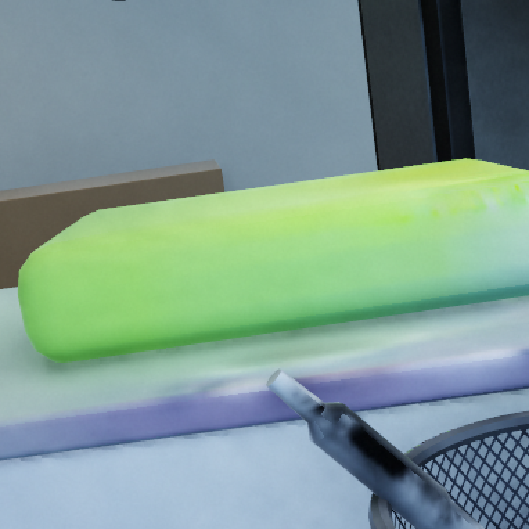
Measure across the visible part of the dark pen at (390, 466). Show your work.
Actual size ≈ 1.1 cm
Endpoints: (369, 491), (402, 452)
Size in pixels = √((402 - 369)² + (491 - 452)²) = 51 px
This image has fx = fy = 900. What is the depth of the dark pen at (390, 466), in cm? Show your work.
Depth = focal length · actual size / size in pixels = 900 · 1.1 / 51 = 19.4 cm
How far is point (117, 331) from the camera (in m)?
0.289
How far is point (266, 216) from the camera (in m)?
0.294
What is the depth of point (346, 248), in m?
0.287
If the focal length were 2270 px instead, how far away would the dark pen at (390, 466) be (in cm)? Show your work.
Depth = focal length · actual size / size in pixels = 2270 · 1.1 / 51 = 49.0 cm
